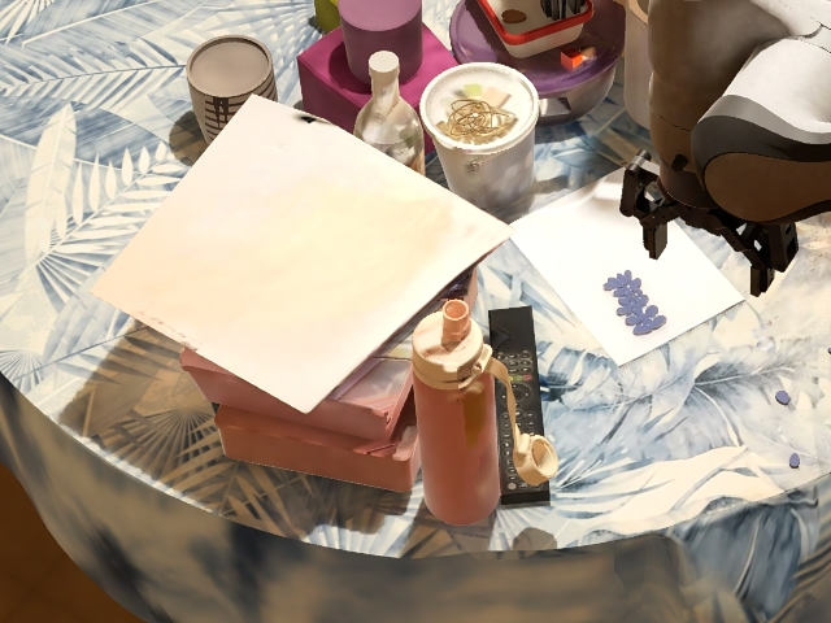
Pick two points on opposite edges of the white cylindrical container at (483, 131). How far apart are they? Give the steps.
Physical size ≈ 12.7 cm
Opposite edges: (420, 98), (533, 158)
Apparent size = √((533 - 420)² + (158 - 98)²) = 128 px
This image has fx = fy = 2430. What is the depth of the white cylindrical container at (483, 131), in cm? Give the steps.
Distance = focal length × physical size / apparent size = 2430 × 12.7 / 128 = 241.1 cm
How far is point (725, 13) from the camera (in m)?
1.725
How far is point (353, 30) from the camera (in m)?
2.384
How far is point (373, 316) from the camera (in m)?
2.182
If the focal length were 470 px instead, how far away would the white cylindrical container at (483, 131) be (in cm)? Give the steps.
Distance = focal length × physical size / apparent size = 470 × 12.7 / 128 = 46.6 cm
